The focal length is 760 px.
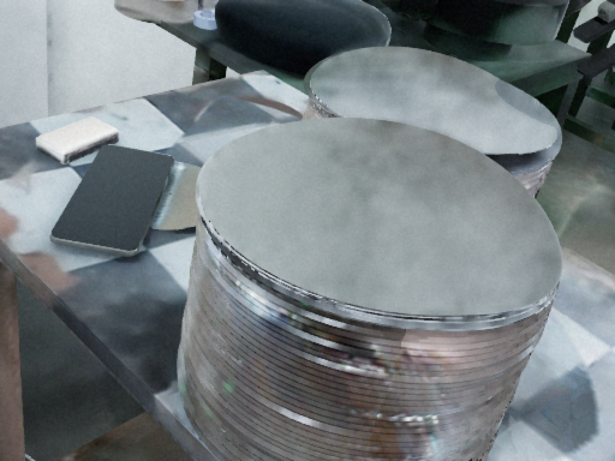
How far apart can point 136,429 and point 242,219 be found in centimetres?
79.8

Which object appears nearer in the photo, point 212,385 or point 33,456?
point 212,385

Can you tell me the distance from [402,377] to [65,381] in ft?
4.137

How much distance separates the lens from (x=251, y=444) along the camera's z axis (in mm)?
467

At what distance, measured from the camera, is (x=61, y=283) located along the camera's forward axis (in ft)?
1.967

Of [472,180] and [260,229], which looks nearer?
[260,229]

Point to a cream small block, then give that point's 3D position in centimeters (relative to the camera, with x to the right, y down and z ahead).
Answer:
[66, 151], at (-23.1, -7.6, 73.4)

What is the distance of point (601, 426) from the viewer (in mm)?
579

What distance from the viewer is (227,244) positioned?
41.9 centimetres

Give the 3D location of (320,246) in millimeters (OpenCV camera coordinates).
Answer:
(7, 9, 433)

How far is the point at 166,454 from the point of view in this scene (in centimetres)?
114.7

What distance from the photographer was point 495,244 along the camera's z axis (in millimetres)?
473

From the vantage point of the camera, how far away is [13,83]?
1.966 metres

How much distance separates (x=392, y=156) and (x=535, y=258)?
0.428 ft

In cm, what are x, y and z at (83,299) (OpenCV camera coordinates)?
(-17.3, 5.3, 59.0)

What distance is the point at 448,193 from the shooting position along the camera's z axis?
0.516 m

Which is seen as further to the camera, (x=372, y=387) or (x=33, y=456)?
(x=33, y=456)

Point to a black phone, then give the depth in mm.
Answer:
(100, 204), 674 mm

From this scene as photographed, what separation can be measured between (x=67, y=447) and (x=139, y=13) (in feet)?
2.581
